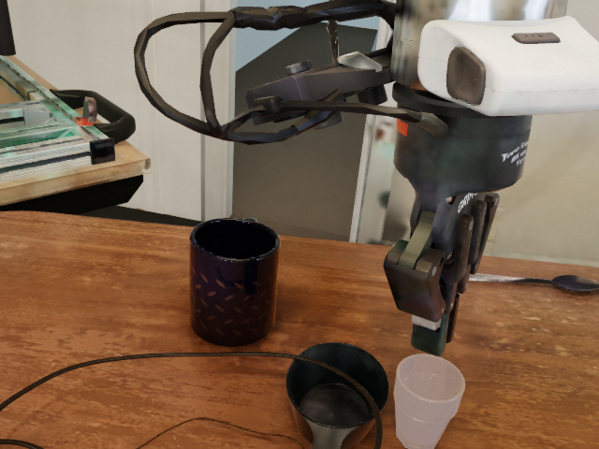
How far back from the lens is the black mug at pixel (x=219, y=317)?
20.8 in.
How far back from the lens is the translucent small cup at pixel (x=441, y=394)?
18.3 in.
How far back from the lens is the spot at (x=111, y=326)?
22.1 in.
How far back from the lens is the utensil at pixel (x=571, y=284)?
26.5 in.
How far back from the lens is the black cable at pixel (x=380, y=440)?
16.1 in.
